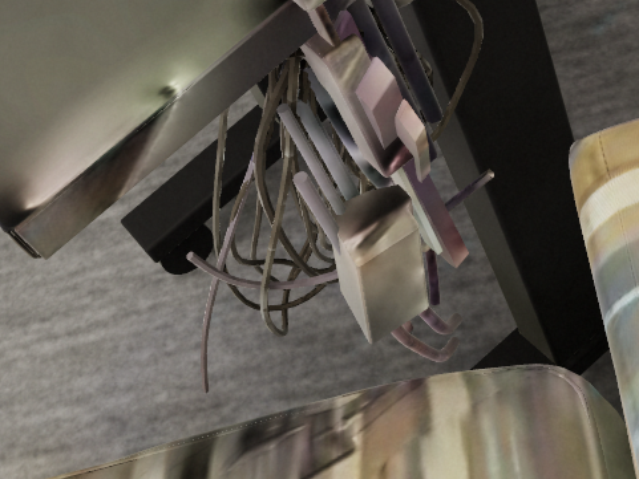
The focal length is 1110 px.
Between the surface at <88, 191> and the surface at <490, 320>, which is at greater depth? surface at <490, 320>
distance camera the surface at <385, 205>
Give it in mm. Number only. 541
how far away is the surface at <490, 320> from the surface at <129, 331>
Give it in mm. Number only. 453
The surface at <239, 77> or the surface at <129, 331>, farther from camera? surface at <129, 331>
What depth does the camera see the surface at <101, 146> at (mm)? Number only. 442
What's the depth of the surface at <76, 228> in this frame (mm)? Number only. 450
